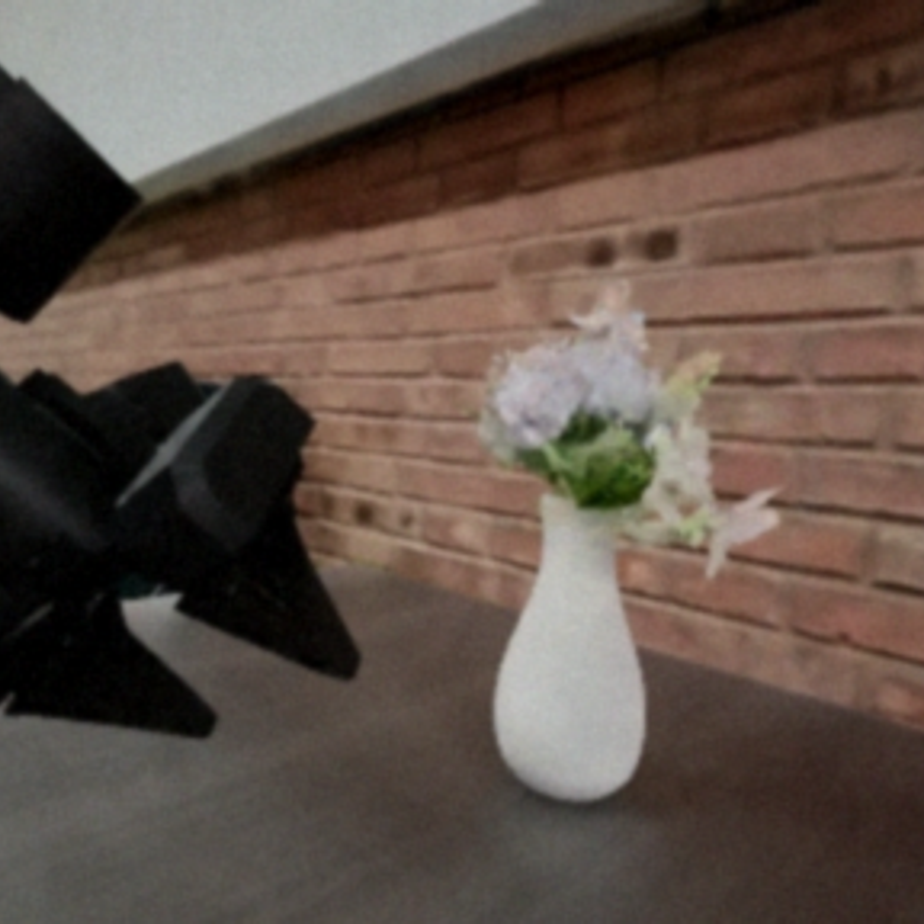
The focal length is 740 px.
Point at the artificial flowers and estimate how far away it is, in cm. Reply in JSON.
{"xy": [604, 383], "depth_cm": 41.4}
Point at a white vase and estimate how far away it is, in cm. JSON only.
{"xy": [588, 720], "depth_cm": 48.3}
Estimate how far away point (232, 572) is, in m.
0.198
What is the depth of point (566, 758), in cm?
48.7
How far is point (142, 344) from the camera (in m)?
1.774
